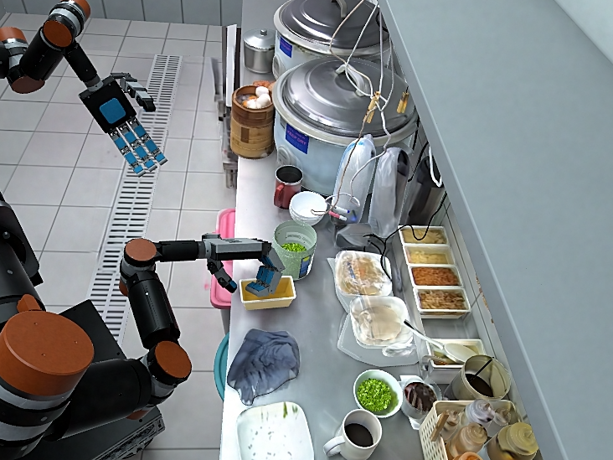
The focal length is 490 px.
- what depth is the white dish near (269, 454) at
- 39.9 in
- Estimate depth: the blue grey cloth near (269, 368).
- 44.0 in
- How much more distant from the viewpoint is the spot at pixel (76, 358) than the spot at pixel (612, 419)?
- 10.7 in
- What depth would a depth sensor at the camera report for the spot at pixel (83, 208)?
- 97.9 in
